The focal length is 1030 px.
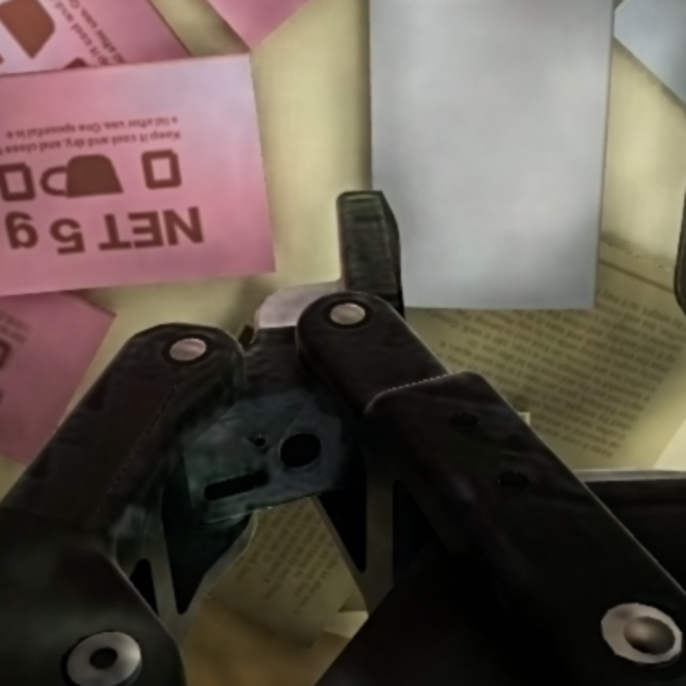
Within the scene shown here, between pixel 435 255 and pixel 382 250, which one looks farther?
pixel 435 255

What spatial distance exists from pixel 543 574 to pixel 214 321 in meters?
0.122

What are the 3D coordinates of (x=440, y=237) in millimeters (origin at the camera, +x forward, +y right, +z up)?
(177, 17, 18)

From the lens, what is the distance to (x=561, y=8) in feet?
0.529

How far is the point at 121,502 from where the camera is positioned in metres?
0.094

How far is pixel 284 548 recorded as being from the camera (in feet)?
0.680

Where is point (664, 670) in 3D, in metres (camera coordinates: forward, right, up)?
(0.071, 0.021, -0.022)

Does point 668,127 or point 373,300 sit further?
point 668,127

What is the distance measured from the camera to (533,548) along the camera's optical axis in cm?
8.1

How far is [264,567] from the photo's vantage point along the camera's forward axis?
0.687 ft

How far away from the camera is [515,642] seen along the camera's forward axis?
0.260ft

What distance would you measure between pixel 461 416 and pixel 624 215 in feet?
0.328

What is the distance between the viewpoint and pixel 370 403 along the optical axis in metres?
0.105

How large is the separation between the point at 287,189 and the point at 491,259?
3.8 centimetres

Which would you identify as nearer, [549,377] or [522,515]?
[522,515]

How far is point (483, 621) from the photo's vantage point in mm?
83

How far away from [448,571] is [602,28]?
107mm

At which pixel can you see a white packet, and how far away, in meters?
(470,191), 0.174 meters
